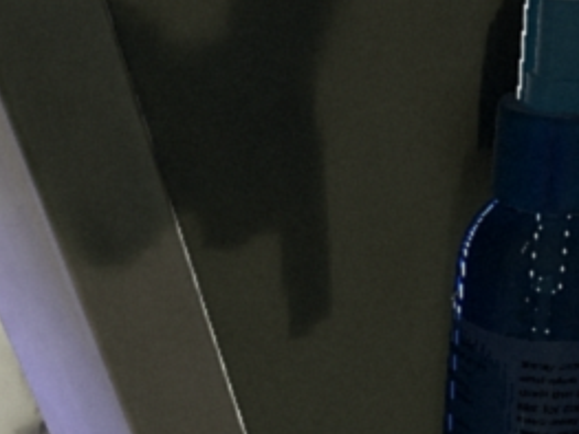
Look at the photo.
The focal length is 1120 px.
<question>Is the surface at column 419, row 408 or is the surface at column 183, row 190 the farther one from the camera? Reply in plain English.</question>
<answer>Comparing the surface at column 183, row 190 and the surface at column 419, row 408, the more distant object is the surface at column 419, row 408.</answer>
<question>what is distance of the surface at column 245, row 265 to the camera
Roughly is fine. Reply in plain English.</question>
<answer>The surface at column 245, row 265 has a depth from the camera of 18cm.</answer>
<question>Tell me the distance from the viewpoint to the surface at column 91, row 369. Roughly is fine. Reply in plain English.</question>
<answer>From the viewpoint of this photo, the surface at column 91, row 369 is 18cm away.</answer>
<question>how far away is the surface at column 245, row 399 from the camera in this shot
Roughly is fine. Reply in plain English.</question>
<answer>Measured from the camera, the surface at column 245, row 399 is 19cm away.</answer>
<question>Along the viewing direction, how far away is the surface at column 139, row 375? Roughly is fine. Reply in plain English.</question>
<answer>From where the picture was taken, the surface at column 139, row 375 is about 18cm away.</answer>
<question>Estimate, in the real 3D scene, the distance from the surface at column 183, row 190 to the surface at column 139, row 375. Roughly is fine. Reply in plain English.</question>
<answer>The distance separating the surface at column 183, row 190 and the surface at column 139, row 375 is roughly 3cm.</answer>
